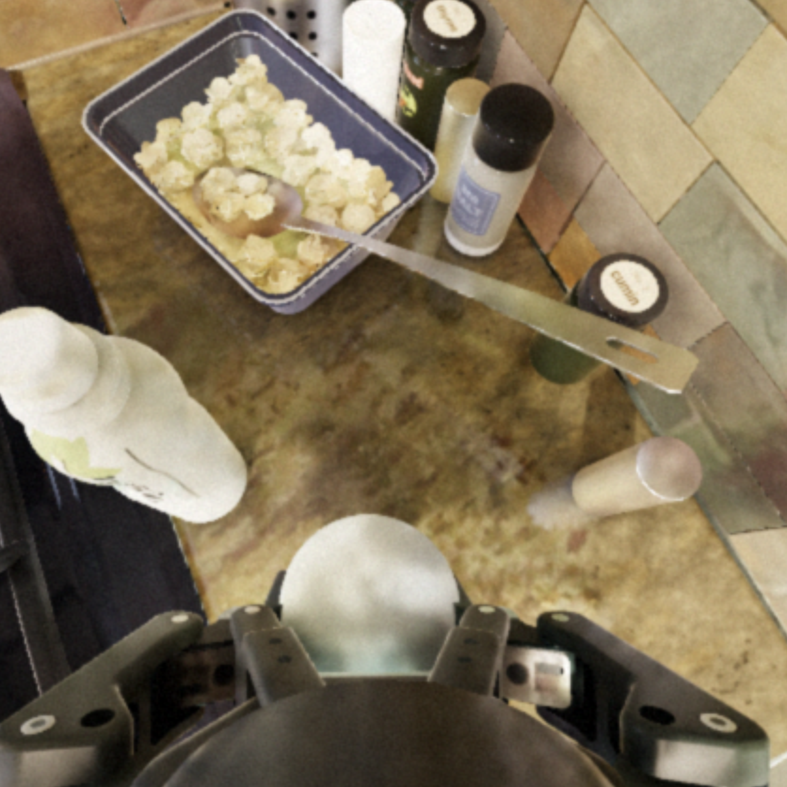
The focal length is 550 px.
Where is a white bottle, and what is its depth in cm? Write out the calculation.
Position in the image: (147, 447)
Opposite edges: (88, 481), (183, 384)
Size in the image = sqrt((183 - 88)^2 + (481 - 384)^2) = 136 px
Real size ≈ 4.5 cm
Distance from the camera = focal length * real size / size in the image = 550 * 4.5 / 136 = 18.2 cm
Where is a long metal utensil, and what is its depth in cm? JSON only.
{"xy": [577, 322], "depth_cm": 25.2}
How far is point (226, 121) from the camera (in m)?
0.36
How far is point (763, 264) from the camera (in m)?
0.23
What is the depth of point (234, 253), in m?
0.35
